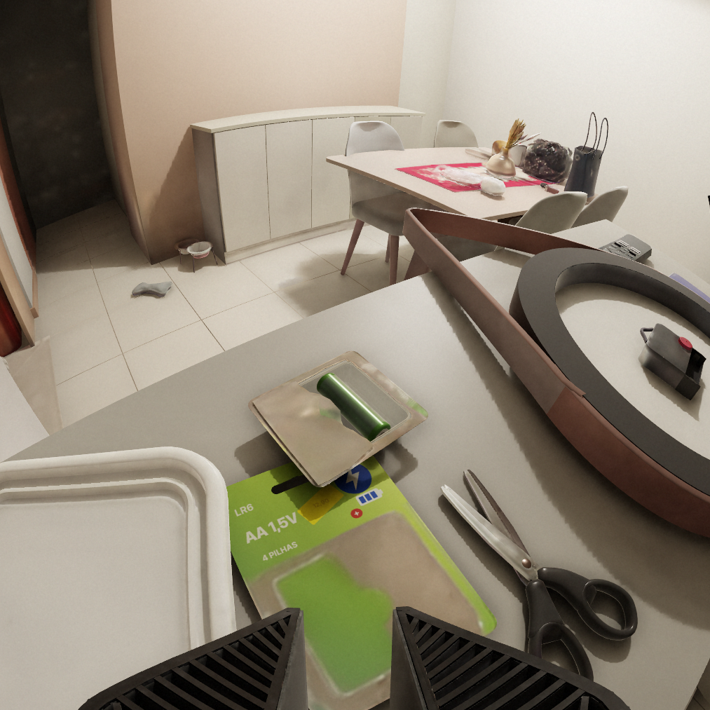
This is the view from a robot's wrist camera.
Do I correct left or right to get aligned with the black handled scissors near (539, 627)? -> right
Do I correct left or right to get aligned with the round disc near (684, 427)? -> right
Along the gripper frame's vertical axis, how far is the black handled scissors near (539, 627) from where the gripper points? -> 3.9 centimetres down
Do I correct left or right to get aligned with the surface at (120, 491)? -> left
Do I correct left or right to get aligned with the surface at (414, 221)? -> right
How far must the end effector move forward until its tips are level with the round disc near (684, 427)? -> approx. 14.1 centimetres
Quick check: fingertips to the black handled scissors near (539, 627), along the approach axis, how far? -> approx. 7.6 centimetres
